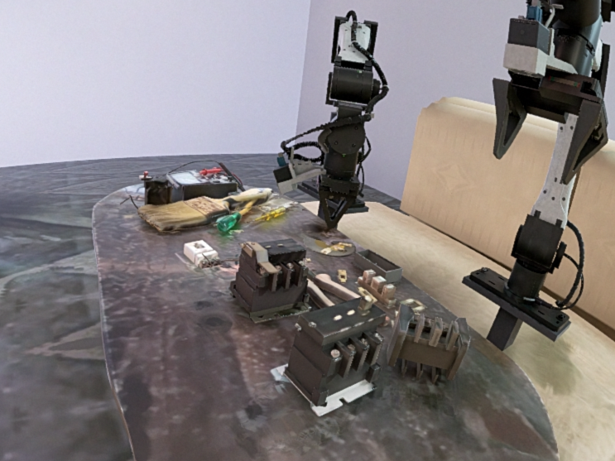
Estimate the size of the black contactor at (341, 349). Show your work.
Physical size: about 10.0 cm
Edge pixels: (287, 377), (377, 332)
Apparent size = sqrt((377 - 287)^2 + (377 - 332)^2) = 101 px
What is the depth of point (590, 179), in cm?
73.1
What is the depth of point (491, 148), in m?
0.997
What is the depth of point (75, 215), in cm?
208.0
